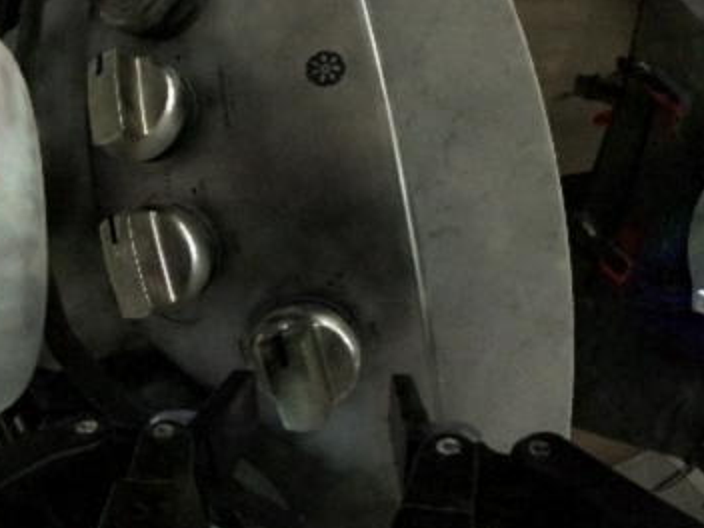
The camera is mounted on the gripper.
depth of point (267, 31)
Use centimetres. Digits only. 12.8
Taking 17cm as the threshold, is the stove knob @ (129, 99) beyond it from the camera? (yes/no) No.
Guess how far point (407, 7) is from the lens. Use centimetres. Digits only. 13.1
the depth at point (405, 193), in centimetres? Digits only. 14.1
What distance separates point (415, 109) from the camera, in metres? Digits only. 0.140
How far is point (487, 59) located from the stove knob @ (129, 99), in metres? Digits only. 0.147
